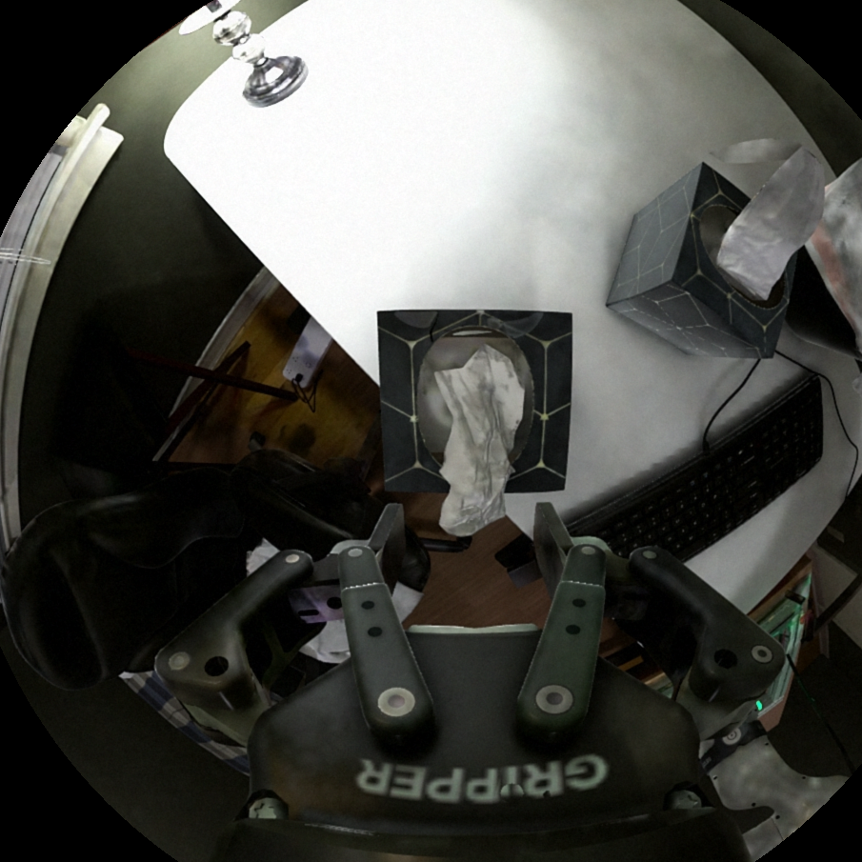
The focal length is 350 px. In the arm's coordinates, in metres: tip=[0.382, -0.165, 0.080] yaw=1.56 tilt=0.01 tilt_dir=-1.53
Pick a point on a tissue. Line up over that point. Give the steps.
Tissue: pixel (471, 504)
Spot straight below the gripper: (470, 488)
Error right in the image ≈ 0.001 m
Error up in the image ≈ -0.009 m
Image right, in the arm's axes = (cos(yaw), sin(yaw)) = (cos(1.56), sin(1.56)) = (0.011, 1.000)
Image up, in the arm's axes = (-sin(yaw), cos(yaw)) = (-1.000, 0.011)
Move = error right * image right + error up * image up = 0.001 * (0.011, 1.000) + (-0.009) * (-1.000, 0.011) = (0.009, 0.001) m
New position = tip + move = (0.382, -0.165) + (0.009, 0.001) = (0.391, -0.164) m
Length of the move = sqrt(0.009^2 + 0.001^2) = 0.009 m
Lined up before the move (within 0.02 m)? 0.009 < 0.02, so yes
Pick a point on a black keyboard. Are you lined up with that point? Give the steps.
Black keyboard: pixel (699, 496)
Spot straight below the gripper: (470, 488)
Error right in the image ≈ 0.257 m
Error up in the image ≈ -0.073 m
Image right, in the arm's axes = (cos(yaw), sin(yaw)) = (cos(1.56), sin(1.56)) = (0.011, 1.000)
Image up, in the arm's axes = (-sin(yaw), cos(yaw)) = (-1.000, 0.011)
Move = error right * image right + error up * image up = 0.257 * (0.011, 1.000) + (-0.073) * (-1.000, 0.011) = (0.076, 0.256) m
New position = tip + move = (0.382, -0.165) + (0.076, 0.256) = (0.458, 0.091) m
Length of the move = sqrt(0.076^2 + 0.256^2) = 0.267 m
Lined up (within 0.02 m)? 0.267 >= 0.02, so no
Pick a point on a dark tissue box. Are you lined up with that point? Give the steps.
Dark tissue box: pixel (677, 290)
Spot straight below the gripper: (470, 488)
Error right in the image ≈ 0.137 m
Error up in the image ≈ 0.118 m
Image right, in the arm's axes = (cos(yaw), sin(yaw)) = (cos(1.56), sin(1.56)) = (0.011, 1.000)
Image up, in the arm's axes = (-sin(yaw), cos(yaw)) = (-1.000, 0.011)
Move = error right * image right + error up * image up = 0.137 * (0.011, 1.000) + 0.118 * (-1.000, 0.011) = (-0.116, 0.138) m
New position = tip + move = (0.382, -0.165) + (-0.116, 0.138) = (0.266, -0.027) m
Length of the move = sqrt((-0.116)^2 + 0.138^2) = 0.180 m
Lined up (within 0.02 m)? 0.180 >= 0.02, so no
